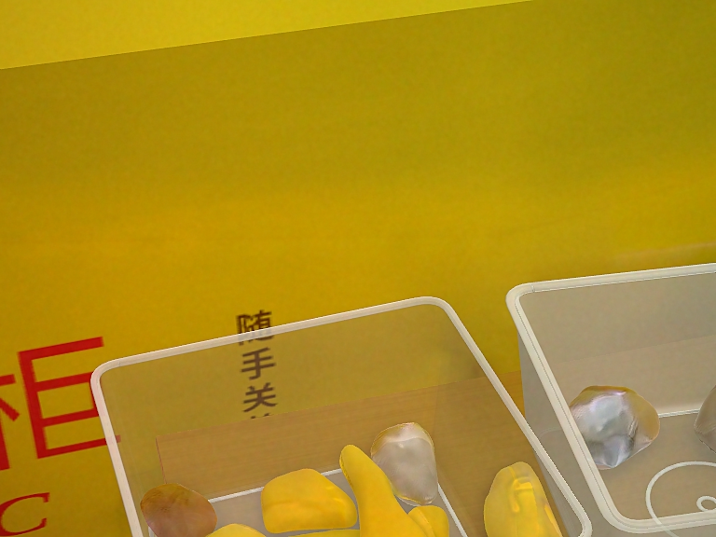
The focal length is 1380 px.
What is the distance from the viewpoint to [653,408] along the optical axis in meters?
1.21

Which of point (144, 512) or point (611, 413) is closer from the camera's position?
point (144, 512)

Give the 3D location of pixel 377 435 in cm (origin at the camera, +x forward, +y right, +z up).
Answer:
(117.9, 1.6, -14.3)

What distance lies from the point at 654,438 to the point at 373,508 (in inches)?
10.71

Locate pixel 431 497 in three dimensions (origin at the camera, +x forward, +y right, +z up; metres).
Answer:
(1.131, 0.060, -0.188)

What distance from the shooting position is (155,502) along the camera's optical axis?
1.11 metres

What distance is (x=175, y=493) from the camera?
1121 millimetres

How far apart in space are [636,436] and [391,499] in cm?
23.3

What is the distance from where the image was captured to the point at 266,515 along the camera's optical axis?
3.684ft

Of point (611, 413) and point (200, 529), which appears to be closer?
point (200, 529)

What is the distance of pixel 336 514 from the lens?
1.11 m

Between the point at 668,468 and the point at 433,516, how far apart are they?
0.729 feet

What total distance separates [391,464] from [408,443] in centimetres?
2.7

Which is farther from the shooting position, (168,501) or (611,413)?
(611,413)

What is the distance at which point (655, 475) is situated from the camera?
117.5cm

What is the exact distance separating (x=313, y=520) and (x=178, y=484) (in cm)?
11.7

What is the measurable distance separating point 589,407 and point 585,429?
2.2cm

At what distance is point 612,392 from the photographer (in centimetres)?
120.4

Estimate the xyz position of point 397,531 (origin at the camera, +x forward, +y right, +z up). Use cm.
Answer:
(107.6, 3.1, -20.6)

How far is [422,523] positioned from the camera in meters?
1.10

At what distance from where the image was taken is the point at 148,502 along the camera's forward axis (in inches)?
44.03
